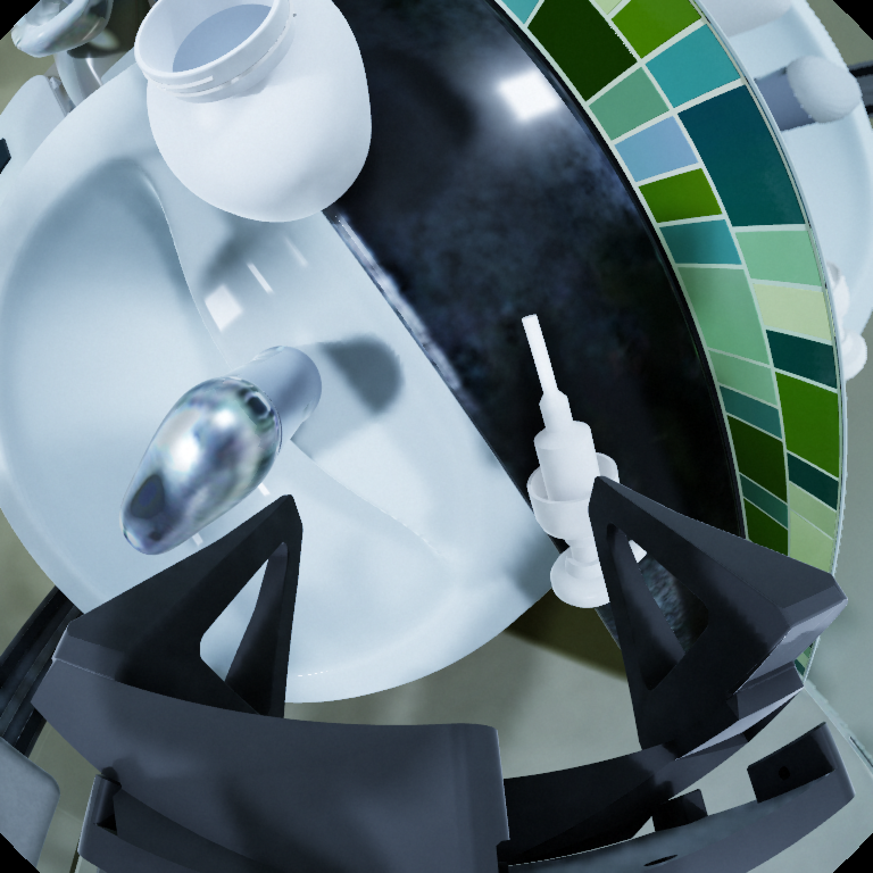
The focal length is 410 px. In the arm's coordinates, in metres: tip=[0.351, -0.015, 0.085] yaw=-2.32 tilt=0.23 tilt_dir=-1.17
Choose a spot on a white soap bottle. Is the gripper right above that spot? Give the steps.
White soap bottle: at (260, 97)
Spot straight below the gripper: (413, 388)
Gap right in the image ≈ -0.038 m
Gap up in the image ≈ 0.112 m
Image right, in the arm's axes = (cos(yaw), sin(yaw)) = (cos(-2.32), sin(-2.32)) = (-0.681, -0.732)
Image up, in the arm's axes = (-sin(yaw), cos(yaw)) = (0.732, -0.681)
Move = gap right × image right + gap up × image up = -0.038 × (-0.681, -0.732) + 0.112 × (0.732, -0.681) = (0.108, -0.048) m
New position = tip + move = (0.351, -0.015) + (0.108, -0.048) = (0.459, -0.063) m
Length of the move = √(0.108² + (-0.048)²) = 0.118 m
Lined up (within 0.02 m)? 0.118 ≥ 0.02, so no
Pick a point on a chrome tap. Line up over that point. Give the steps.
Chrome tap: at (274, 373)
Spot straight below the gripper: (413, 388)
Gap right in the image ≈ -0.070 m
Gap up in the image ≈ 0.028 m
Image right, in the arm's axes = (cos(yaw), sin(yaw)) = (cos(-2.32), sin(-2.32)) = (-0.681, -0.732)
Image up, in the arm's axes = (-sin(yaw), cos(yaw)) = (0.732, -0.681)
Move = gap right × image right + gap up × image up = -0.070 × (-0.681, -0.732) + 0.028 × (0.732, -0.681) = (0.068, 0.032) m
New position = tip + move = (0.351, -0.015) + (0.068, 0.032) = (0.419, 0.017) m
Length of the move = √(0.068² + 0.032²) = 0.075 m
Lined up already (within 0.02 m)? 0.075 ≥ 0.02, so no
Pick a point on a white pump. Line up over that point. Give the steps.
White pump: at (572, 449)
Spot straight below the gripper: (413, 388)
Gap right in the image ≈ 0.056 m
Gap up in the image ≈ -0.003 m
Image right, in the arm's axes = (cos(yaw), sin(yaw)) = (cos(-2.32), sin(-2.32)) = (-0.681, -0.732)
Image up, in the arm's axes = (-sin(yaw), cos(yaw)) = (0.732, -0.681)
Move = gap right × image right + gap up × image up = 0.056 × (-0.681, -0.732) + (-0.003) × (0.732, -0.681) = (-0.040, -0.039) m
New position = tip + move = (0.351, -0.015) + (-0.040, -0.039) = (0.311, -0.054) m
Length of the move = √((-0.040)² + (-0.039)²) = 0.056 m
Lined up already (within 0.02 m)? 0.056 ≥ 0.02, so no
